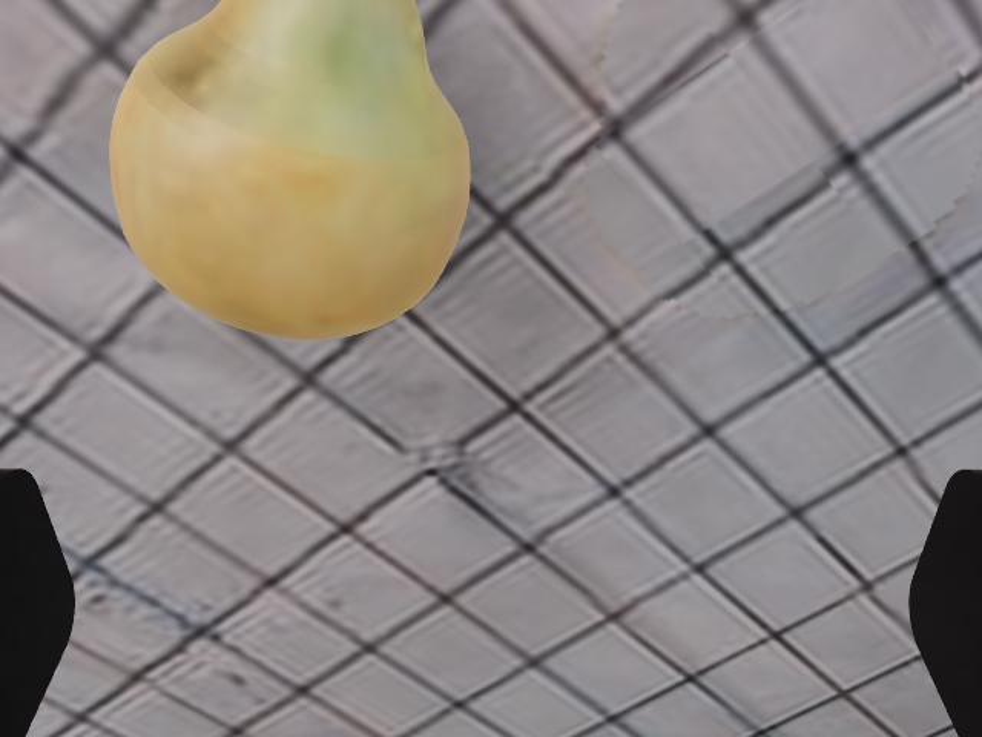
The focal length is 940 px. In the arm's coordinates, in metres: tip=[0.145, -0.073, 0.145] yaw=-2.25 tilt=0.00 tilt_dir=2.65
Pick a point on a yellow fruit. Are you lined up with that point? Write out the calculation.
Yellow fruit: at (333, 115)
Where the gripper would land: (491, 50)
Offset right in the picture: about -0.028 m
Offset up in the picture: about 0.007 m (measured parallel to the ground, though from here the point appears below the landing spot)
Picture right, in the arm's axes = (cos(yaw), sin(yaw)) = (cos(-2.25), sin(-2.25)) = (-0.628, -0.778)
Picture up, in the arm's axes = (-sin(yaw), cos(yaw)) = (0.778, -0.628)
Move = offset right * picture right + offset up * picture up = -0.028 * (-0.628, -0.778) + 0.007 * (0.778, -0.628) = (0.023, 0.017) m
Goal = tip + move = (0.145, -0.073) + (0.023, 0.017) = (0.168, -0.056) m
Distance to move = sqrt(0.023^2 + 0.017^2) = 0.029 m
Lined up (within 0.02 m)? 0.029 >= 0.02, so no
